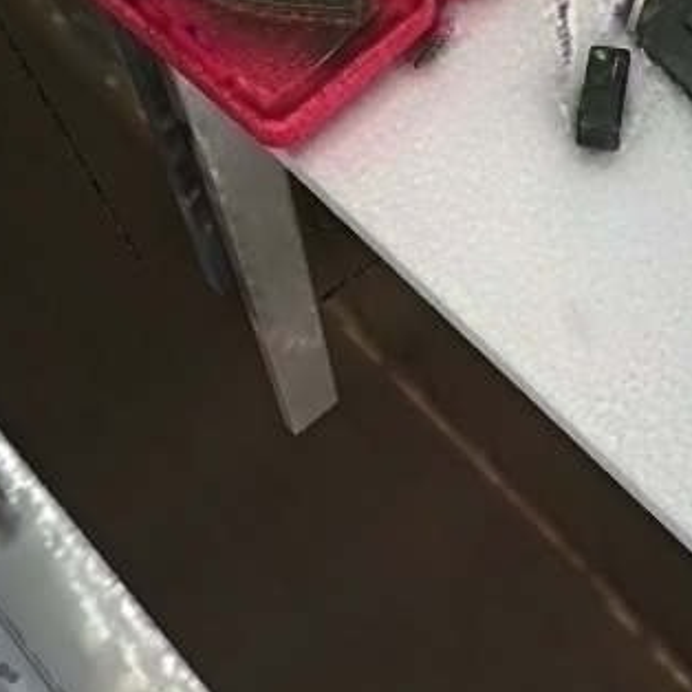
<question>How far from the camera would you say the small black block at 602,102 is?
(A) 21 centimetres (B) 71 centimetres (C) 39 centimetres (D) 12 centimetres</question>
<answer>B</answer>
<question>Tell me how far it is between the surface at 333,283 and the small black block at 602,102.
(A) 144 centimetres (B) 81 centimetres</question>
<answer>B</answer>
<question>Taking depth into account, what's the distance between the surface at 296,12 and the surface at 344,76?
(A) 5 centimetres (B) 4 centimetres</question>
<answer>A</answer>
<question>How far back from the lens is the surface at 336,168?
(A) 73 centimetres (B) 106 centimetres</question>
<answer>A</answer>
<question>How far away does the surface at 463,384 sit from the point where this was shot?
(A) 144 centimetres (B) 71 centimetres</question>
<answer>A</answer>
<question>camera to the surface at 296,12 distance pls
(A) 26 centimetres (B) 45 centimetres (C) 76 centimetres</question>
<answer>C</answer>
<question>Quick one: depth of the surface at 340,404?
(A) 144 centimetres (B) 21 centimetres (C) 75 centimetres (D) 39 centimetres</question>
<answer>A</answer>
